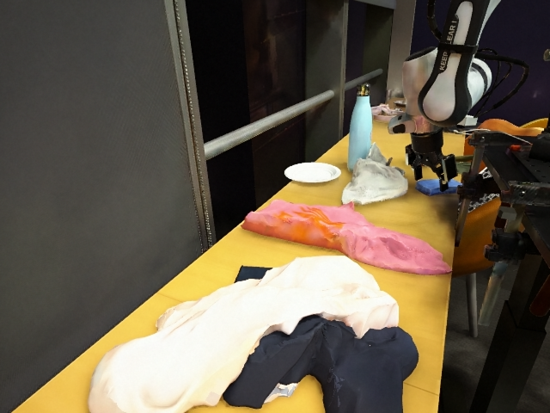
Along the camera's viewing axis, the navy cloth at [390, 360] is 42 cm out.
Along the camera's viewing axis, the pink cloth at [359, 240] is 68 cm out.
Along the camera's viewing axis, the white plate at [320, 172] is 112 cm out.
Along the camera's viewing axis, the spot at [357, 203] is 89 cm out.
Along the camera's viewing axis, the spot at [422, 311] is 55 cm out.
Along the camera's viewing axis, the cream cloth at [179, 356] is 44 cm out.
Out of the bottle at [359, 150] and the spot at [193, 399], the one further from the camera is the bottle at [359, 150].
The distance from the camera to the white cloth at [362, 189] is 94 cm.
